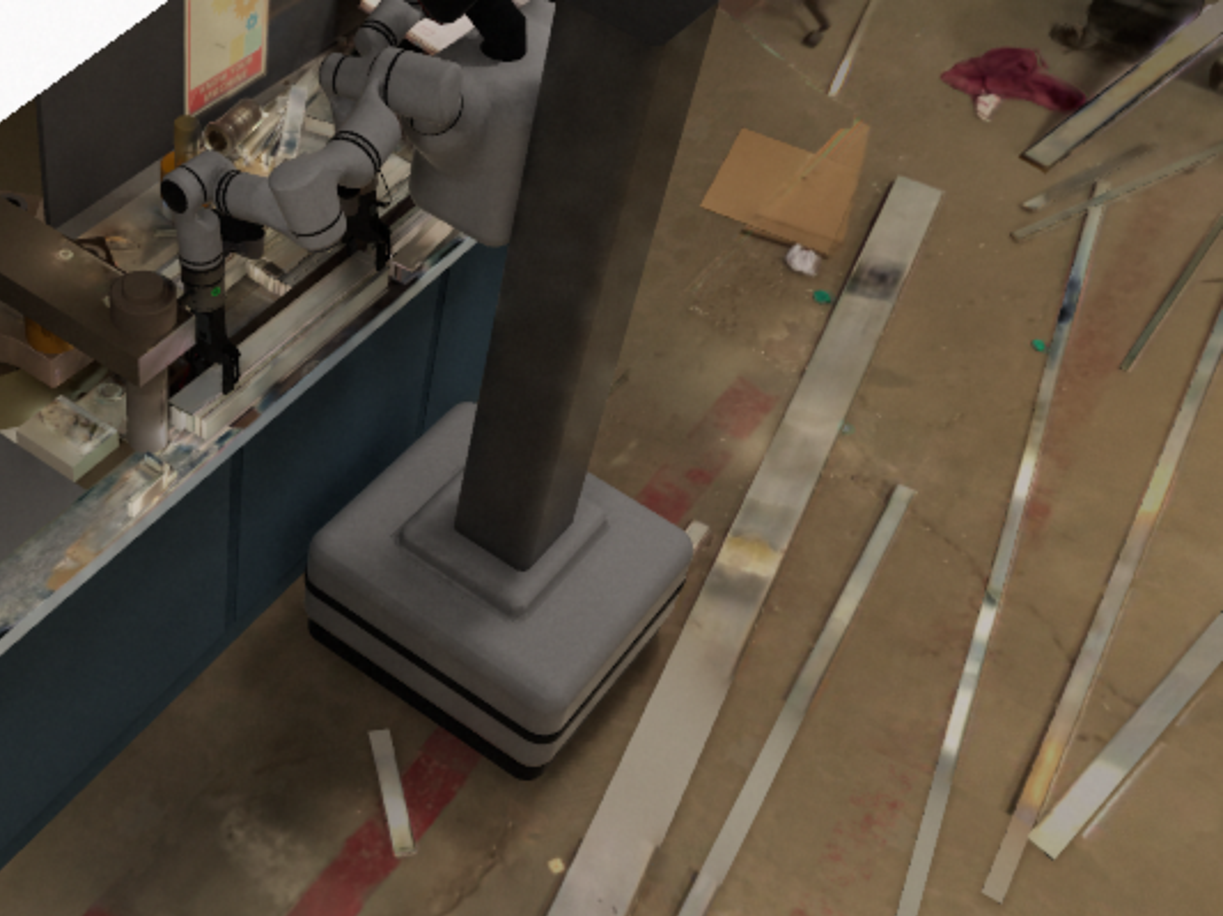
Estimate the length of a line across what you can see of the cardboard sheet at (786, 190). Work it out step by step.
Real size ~ 33.8 cm
Opposite edges: (720, 166), (844, 212)
Apparent size = sqrt((844 - 720)**2 + (212 - 166)**2) = 132 px
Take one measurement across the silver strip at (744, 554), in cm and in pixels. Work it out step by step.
Real size ~ 12.8 cm
Opposite edges: (722, 544), (780, 571)
Apparent size = sqrt((780 - 722)**2 + (571 - 544)**2) = 64 px
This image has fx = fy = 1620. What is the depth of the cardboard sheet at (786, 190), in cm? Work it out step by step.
Depth = focal length * real size / apparent size = 1620 * 33.8 / 132 = 414.8 cm
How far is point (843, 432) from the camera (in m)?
3.63
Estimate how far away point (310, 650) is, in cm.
304.2
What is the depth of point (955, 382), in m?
3.79
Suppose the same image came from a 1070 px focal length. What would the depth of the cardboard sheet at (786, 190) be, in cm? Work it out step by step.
Depth = focal length * real size / apparent size = 1070 * 33.8 / 132 = 274.0 cm
